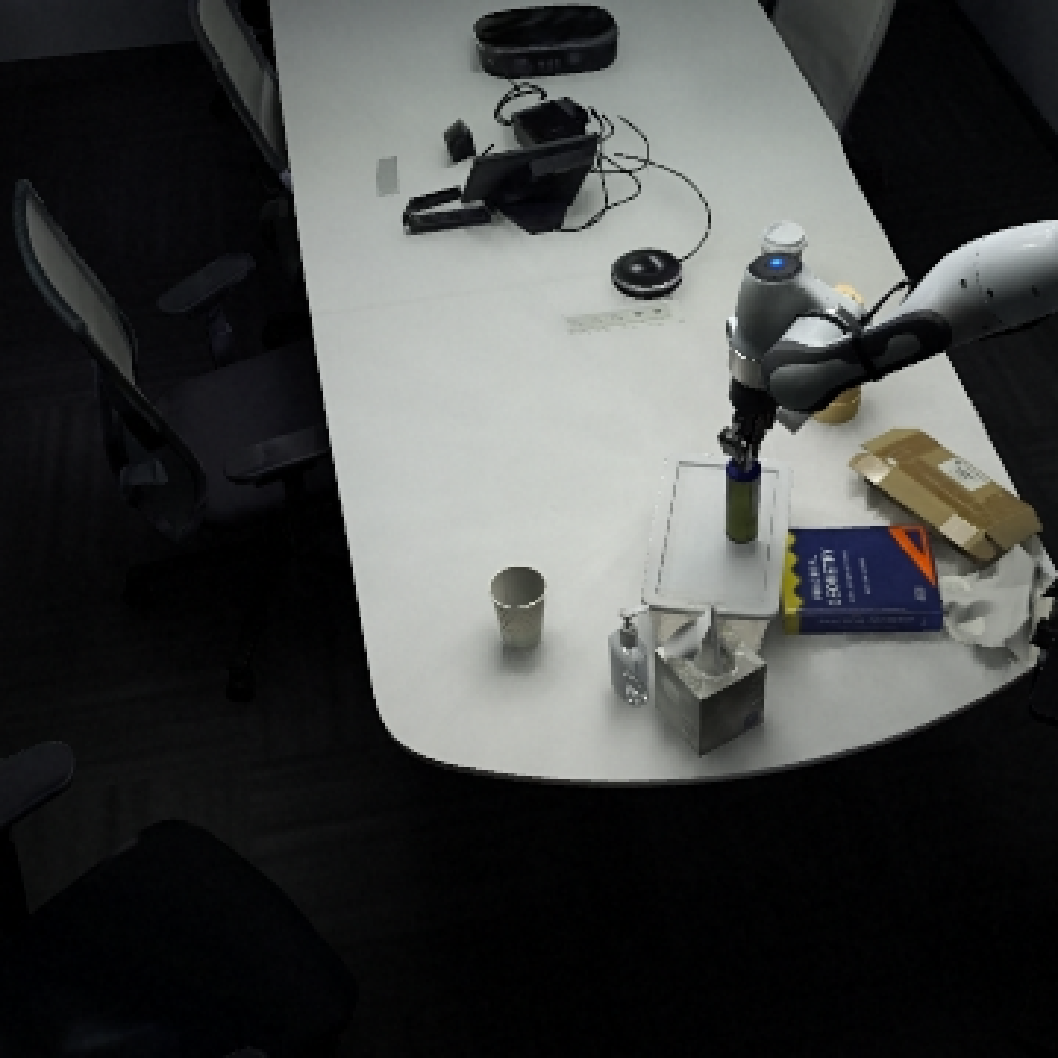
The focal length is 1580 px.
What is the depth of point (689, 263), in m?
3.092
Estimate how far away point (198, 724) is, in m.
3.233
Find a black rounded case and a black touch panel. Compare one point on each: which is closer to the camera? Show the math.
Black rounded case: at (580, 48), depth: about 357.7 cm
Black touch panel: at (504, 177), depth: about 315.6 cm
Comparison: 315.6 < 357.7
Closer to the camera: black touch panel
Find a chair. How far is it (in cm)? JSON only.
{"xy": [236, 465], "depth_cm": 286.1}
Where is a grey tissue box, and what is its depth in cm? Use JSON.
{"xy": [706, 724], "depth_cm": 219.9}
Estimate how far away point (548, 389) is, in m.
2.833
